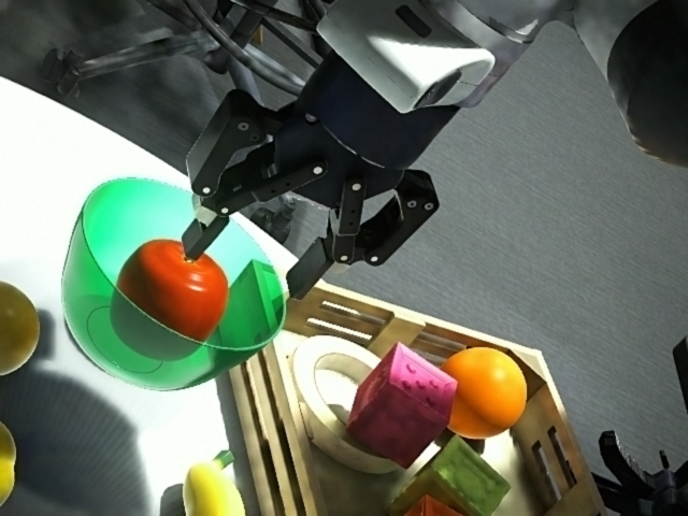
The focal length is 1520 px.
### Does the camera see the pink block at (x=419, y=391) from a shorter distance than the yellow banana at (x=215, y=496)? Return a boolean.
false

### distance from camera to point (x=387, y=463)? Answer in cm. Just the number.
105.9

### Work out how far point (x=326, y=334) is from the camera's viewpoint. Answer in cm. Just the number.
113.7

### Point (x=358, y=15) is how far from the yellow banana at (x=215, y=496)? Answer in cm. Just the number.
32.3

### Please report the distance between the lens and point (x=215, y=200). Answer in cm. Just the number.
83.3

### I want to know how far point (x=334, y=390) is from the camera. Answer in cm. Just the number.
110.6

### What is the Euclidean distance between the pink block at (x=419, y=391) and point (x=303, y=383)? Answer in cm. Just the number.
8.2

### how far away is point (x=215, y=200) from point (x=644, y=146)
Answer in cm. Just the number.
23.5

